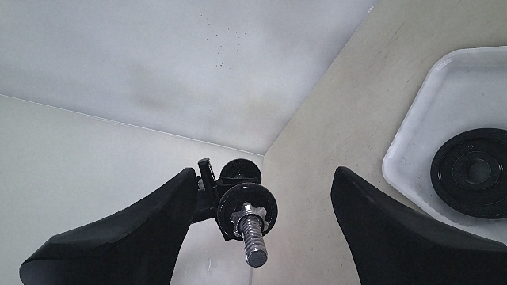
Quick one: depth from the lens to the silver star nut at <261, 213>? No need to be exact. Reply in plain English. From the viewpoint of this photo, the silver star nut at <261, 213> is 30 cm away.
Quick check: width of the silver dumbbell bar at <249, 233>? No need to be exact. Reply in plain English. To fit around the silver dumbbell bar at <249, 233>, the fingers should spread 2 cm.
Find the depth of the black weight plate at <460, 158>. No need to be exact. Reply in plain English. Relative to the camera, the black weight plate at <460, 158> sits at a depth of 24 cm.
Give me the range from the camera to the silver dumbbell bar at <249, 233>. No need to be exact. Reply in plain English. From where the picture was taken, the silver dumbbell bar at <249, 233> is about 26 cm away.
